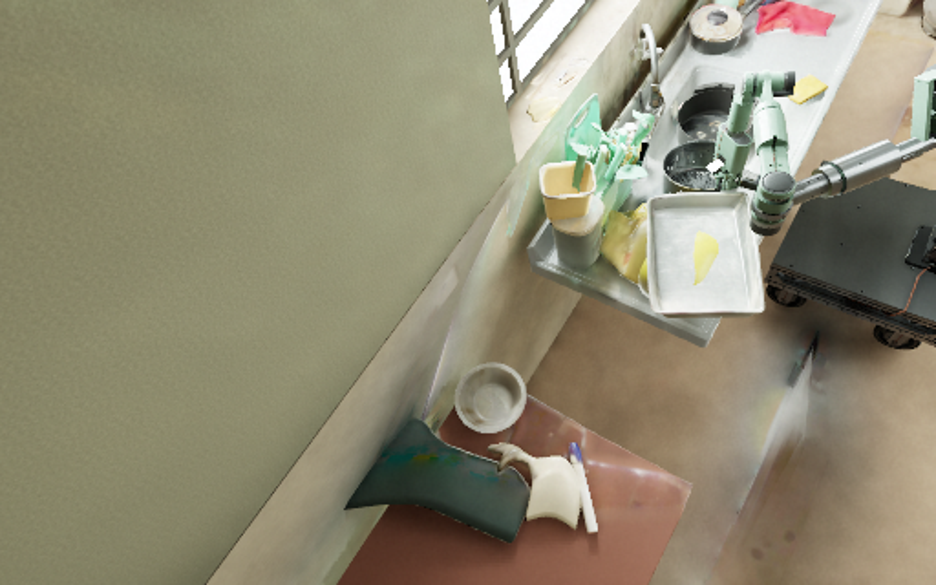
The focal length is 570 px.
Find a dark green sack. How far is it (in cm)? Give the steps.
Pixel: (454, 496)
Edge pixels: (376, 462), (530, 494)
Apparent size = sqrt((530 - 376)**2 + (494 - 462)**2) = 157 px
True size ~ 40.9 cm
Distance from the camera = focal length * true size / apparent size = 570 * 40.9 / 157 = 148.5 cm
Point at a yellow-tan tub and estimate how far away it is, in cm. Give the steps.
Pixel: (569, 198)
Edge pixels: (565, 162), (571, 217)
Apparent size = sqrt((571 - 565)**2 + (217 - 162)**2) = 55 px
True size ~ 14.2 cm
Distance from the camera = focal length * true size / apparent size = 570 * 14.2 / 55 = 147.2 cm
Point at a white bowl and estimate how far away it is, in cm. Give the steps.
Pixel: (496, 388)
Edge pixels: (464, 423), (515, 373)
Apparent size = sqrt((515 - 464)**2 + (423 - 373)**2) = 71 px
True size ~ 19.9 cm
Distance from the camera = focal length * true size / apparent size = 570 * 19.9 / 71 = 159.8 cm
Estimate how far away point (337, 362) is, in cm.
118.7
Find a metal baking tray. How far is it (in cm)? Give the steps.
Pixel: (677, 289)
Edge pixels: (647, 255), (758, 255)
Apparent size = 758 - 647 = 111 px
True size ~ 26.6 cm
Distance from the camera = focal length * true size / apparent size = 570 * 26.6 / 111 = 136.6 cm
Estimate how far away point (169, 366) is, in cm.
83.4
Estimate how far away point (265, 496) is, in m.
1.169
